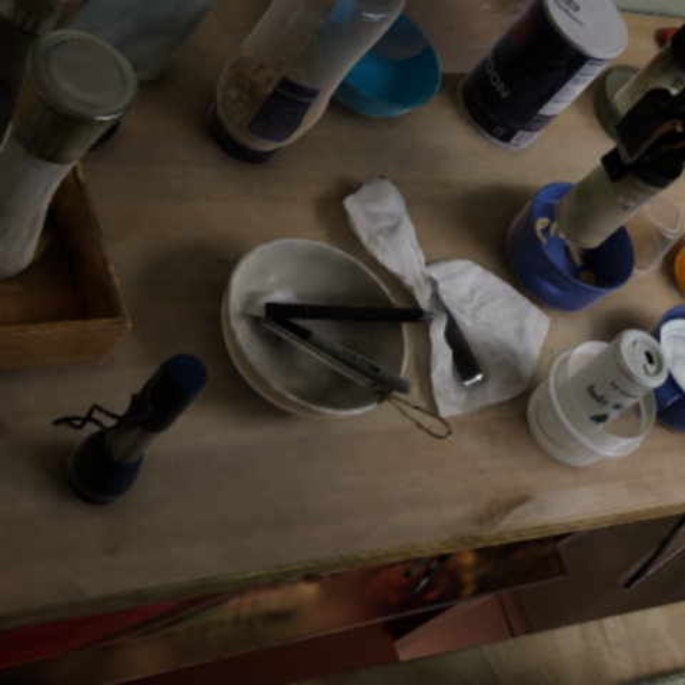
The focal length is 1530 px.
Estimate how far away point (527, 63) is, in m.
1.287
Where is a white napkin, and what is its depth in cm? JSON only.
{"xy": [510, 323], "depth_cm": 125.4}
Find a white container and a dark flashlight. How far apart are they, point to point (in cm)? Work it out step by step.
White container: pixel (597, 380), depth: about 115.9 cm
Dark flashlight: pixel (104, 458), depth: about 94.0 cm
Difference in the image plane: about 32.6 cm
Depth difference = 115.9 - 94.0 = 21.9 cm
Total distance = sqrt(difference in the image plane^2 + depth difference^2) = sqrt(32.6^2 + 21.9^2) = 39.3 cm
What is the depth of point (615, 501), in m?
1.223
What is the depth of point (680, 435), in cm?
130.2
